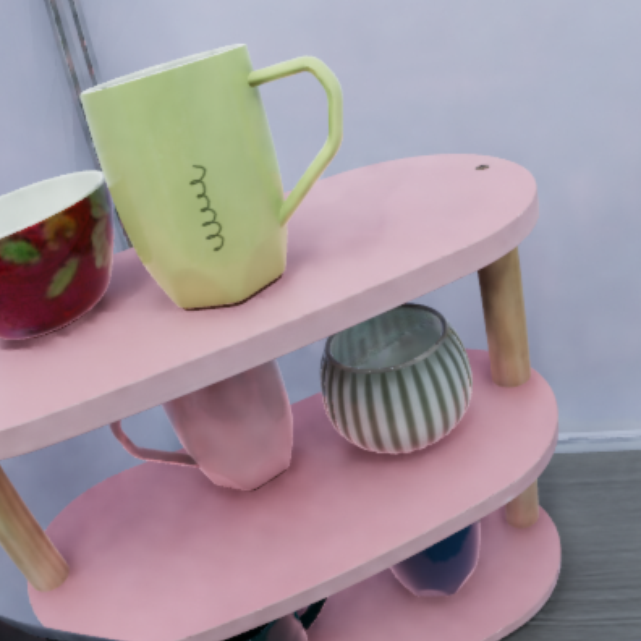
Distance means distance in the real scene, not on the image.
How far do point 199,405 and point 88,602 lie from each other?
0.15 m

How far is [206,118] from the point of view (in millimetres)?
244

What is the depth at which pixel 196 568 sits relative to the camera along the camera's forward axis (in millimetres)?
370

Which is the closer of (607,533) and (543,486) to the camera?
(607,533)

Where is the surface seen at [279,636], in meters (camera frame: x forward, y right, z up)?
(0.419, -0.029, -0.233)

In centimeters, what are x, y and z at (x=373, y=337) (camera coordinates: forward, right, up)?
(46.7, 3.9, -1.3)

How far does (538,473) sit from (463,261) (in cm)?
17.4

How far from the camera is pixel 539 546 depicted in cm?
50.6

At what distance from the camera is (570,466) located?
0.61 metres

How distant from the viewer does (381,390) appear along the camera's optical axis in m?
0.38

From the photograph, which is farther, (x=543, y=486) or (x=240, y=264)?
(x=543, y=486)

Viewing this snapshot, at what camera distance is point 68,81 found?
0.61 m

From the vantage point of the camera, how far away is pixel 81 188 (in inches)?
13.95

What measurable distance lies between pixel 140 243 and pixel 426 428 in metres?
0.21

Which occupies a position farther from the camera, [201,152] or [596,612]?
[596,612]

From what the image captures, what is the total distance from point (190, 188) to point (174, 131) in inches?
0.99

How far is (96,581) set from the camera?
0.37 metres

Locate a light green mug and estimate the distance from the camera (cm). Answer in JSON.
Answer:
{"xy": [151, 141], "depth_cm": 24.2}
